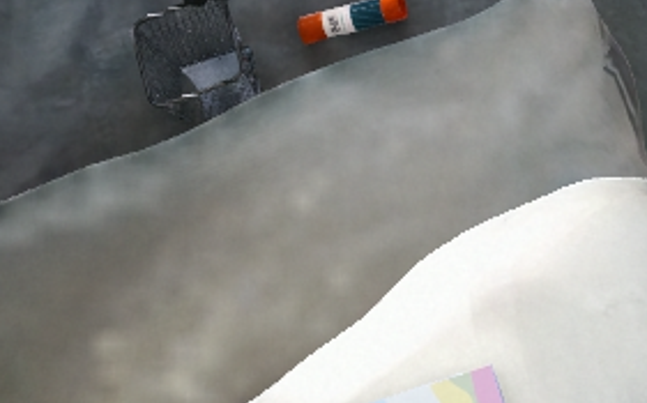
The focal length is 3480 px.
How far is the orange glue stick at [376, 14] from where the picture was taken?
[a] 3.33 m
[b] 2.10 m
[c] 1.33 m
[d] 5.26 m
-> a
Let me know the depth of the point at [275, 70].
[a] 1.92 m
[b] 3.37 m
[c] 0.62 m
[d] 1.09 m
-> b
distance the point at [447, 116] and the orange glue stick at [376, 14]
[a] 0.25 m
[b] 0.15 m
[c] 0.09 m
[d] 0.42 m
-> a
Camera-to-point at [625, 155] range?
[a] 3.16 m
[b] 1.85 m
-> a
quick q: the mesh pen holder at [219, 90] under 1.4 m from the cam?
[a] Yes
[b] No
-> b
